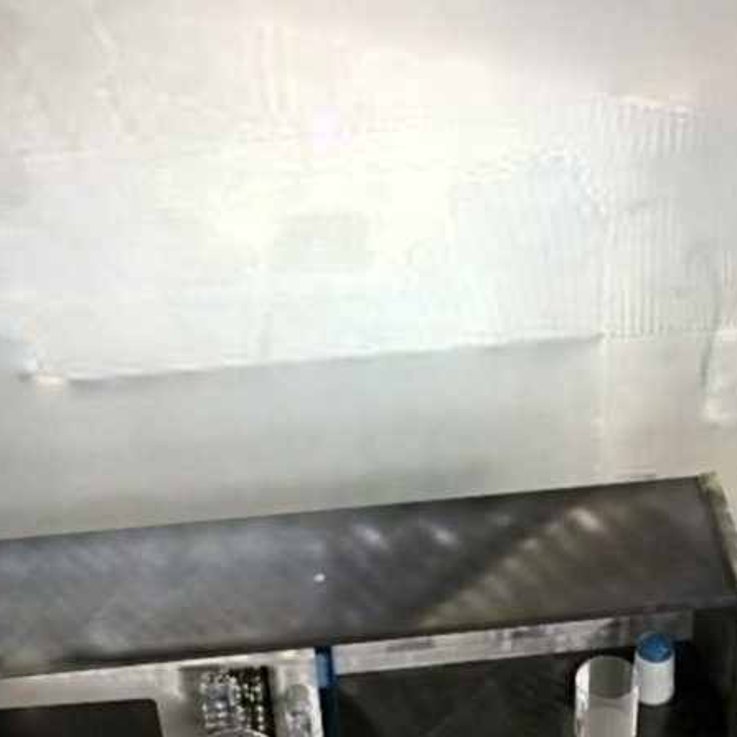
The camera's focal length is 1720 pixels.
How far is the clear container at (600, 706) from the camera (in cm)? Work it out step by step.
True span ≈ 4.7 cm
Opposite edges: (575, 703), (637, 706)
Span in the image = √((637 - 575)² + (706 - 703)²) = 62 px
Depth = focal length × true span / span in the image = 1720 × 4.7 / 62 = 130.4 cm
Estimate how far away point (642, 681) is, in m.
1.353
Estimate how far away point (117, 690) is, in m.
1.211
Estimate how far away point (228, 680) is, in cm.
121.4
